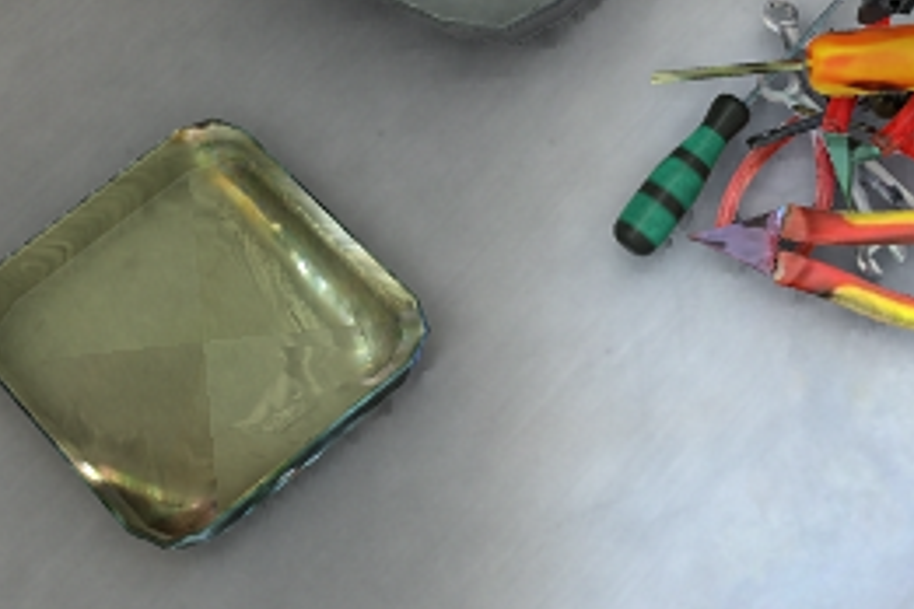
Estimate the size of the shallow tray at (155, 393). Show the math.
True size ≈ 17.6 cm
Opposite edges: (53, 446), (332, 214)
Apparent size = √((332 - 53)² + (446 - 214)²) = 363 px
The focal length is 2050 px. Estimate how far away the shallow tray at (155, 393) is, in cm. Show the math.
Distance = focal length · true size / apparent size = 2050 · 17.6 / 363 = 99.4 cm
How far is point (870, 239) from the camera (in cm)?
101.1
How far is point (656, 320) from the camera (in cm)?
102.8
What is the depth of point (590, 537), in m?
0.97
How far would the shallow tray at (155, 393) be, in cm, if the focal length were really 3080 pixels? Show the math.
Distance = focal length · true size / apparent size = 3080 · 17.6 / 363 = 149.3 cm
